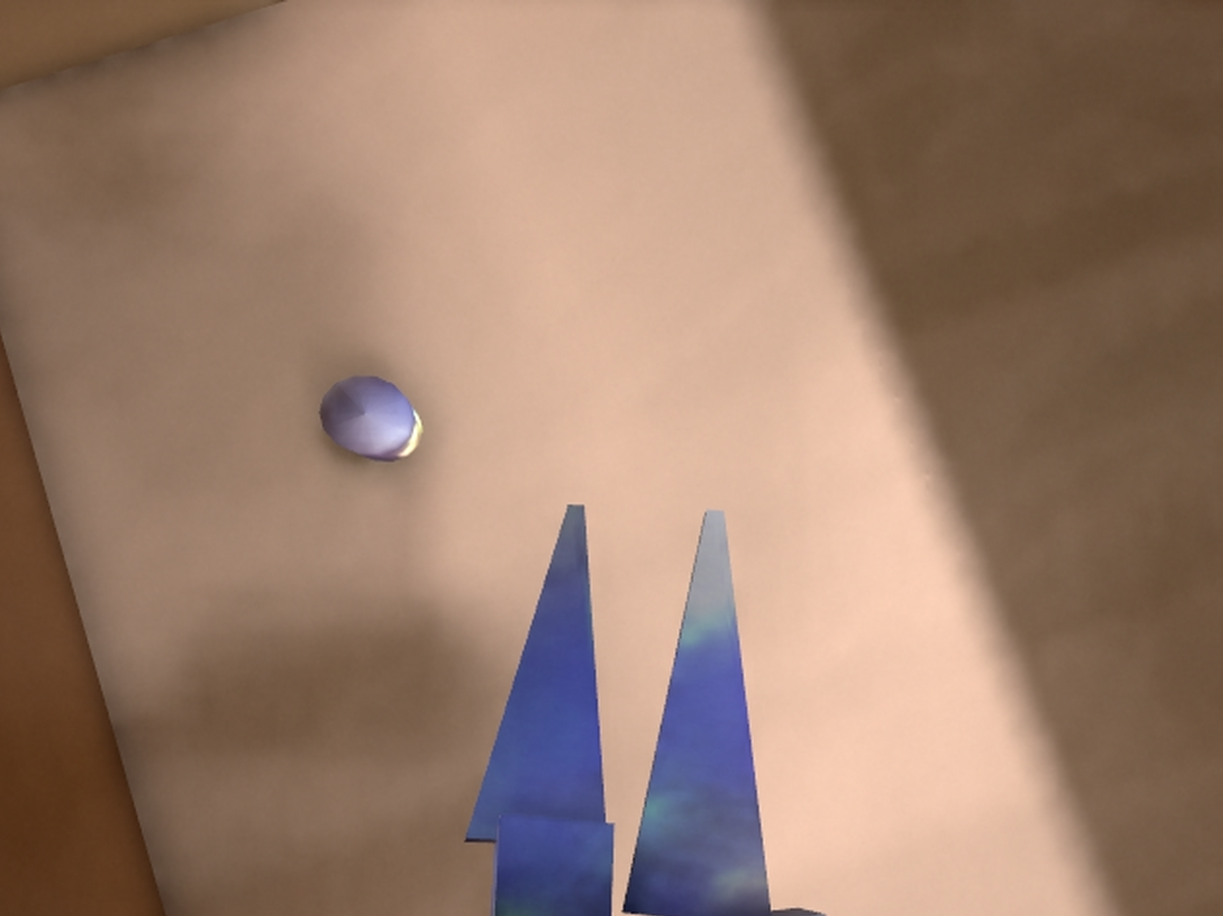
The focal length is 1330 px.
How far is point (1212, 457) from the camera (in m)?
0.273
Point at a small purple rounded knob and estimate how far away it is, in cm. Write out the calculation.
Location: (383, 429)
Endpoints: (335, 384), (406, 455)
Size in the image = sqrt((406 - 335)^2 + (455 - 384)^2) = 100 px
Real size: about 1.9 cm
Depth = focal length * real size / size in the image = 1330 * 1.9 / 100 = 25.3 cm
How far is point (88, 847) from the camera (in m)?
0.234
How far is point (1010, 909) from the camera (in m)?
0.258
